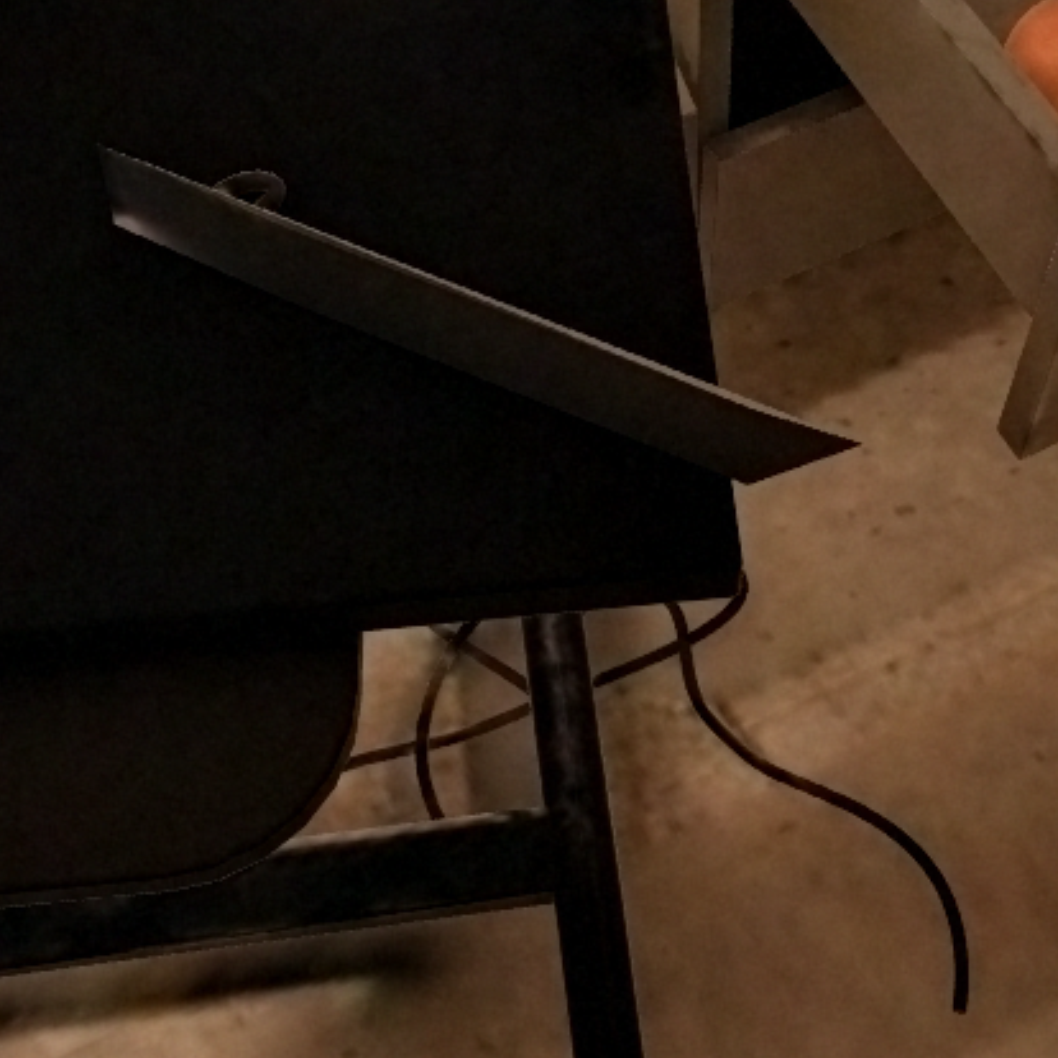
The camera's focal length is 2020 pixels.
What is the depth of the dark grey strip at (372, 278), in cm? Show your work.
Physical size: about 21.8 cm
Edges: (100, 157), (797, 467)
Size in the image = sqrt((797 - 100)^2 + (467 - 157)^2) = 763 px
Depth = focal length * physical size / size in the image = 2020 * 21.8 / 763 = 57.7 cm
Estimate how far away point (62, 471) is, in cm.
55.4
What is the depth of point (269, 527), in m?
0.543
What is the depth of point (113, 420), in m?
0.564
